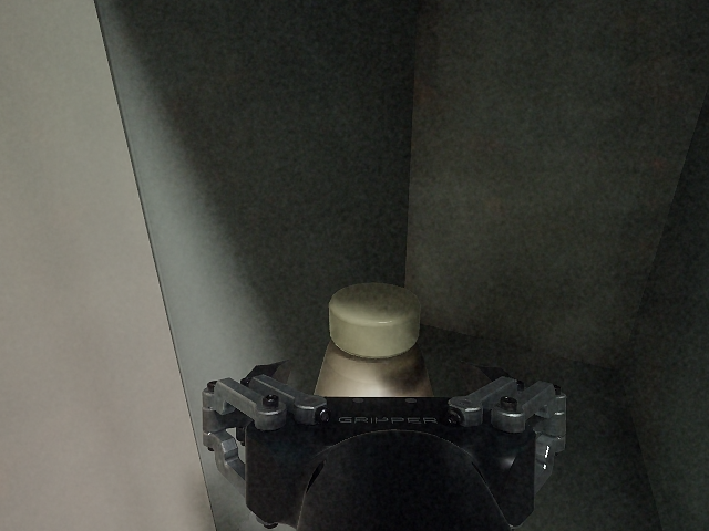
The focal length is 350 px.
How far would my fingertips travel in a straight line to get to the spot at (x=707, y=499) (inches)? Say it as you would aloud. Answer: twelve inches
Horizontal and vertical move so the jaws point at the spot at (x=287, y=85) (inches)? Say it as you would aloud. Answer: left three inches, up nine inches
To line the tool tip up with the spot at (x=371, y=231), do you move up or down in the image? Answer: up
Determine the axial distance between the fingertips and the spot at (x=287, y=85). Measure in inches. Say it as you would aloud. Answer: four inches
